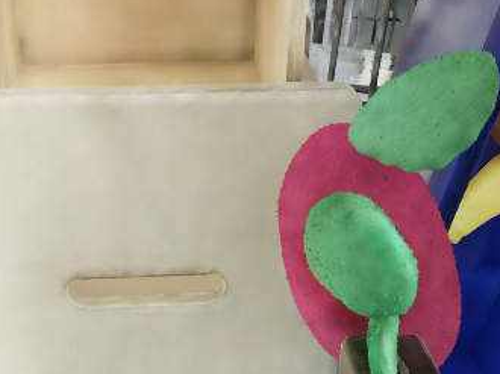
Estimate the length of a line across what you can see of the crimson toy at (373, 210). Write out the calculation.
Physical span ≈ 3.7 cm
Endpoints: (278, 195), (443, 222)
Apparent span = sqrt((443 - 278)^2 + (222 - 195)^2) = 167 px
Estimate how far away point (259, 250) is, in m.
0.318
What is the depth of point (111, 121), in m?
0.286
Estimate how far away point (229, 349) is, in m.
0.341
